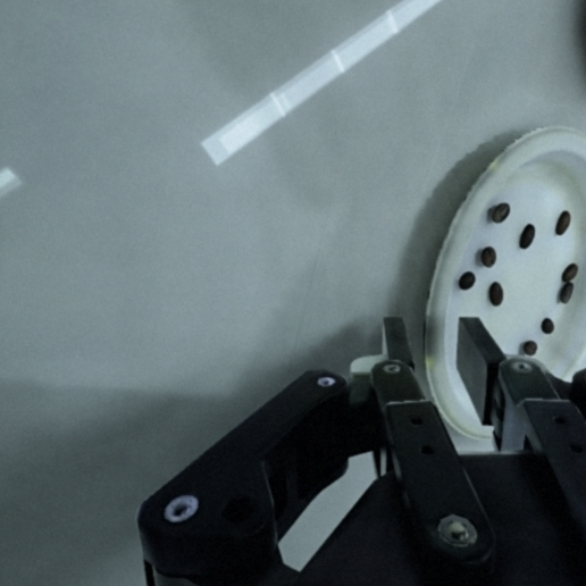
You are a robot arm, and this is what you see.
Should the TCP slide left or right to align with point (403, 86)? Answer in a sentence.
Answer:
To reach point (403, 86), the hand has to go left.
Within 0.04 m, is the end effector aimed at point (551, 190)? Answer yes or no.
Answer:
No.
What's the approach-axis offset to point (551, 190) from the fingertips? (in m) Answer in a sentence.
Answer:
The remaining forward travel before the fingers are even with point (551, 190) is 0.072 m.
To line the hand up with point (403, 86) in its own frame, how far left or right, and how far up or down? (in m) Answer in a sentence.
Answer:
To line the gripper up with point (403, 86) in its own frame, it should move 0.011 m left and 0.091 m up.
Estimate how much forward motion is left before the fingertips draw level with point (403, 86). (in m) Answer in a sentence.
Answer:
To be level with point (403, 86), the gripper must still advance 0.016 m.
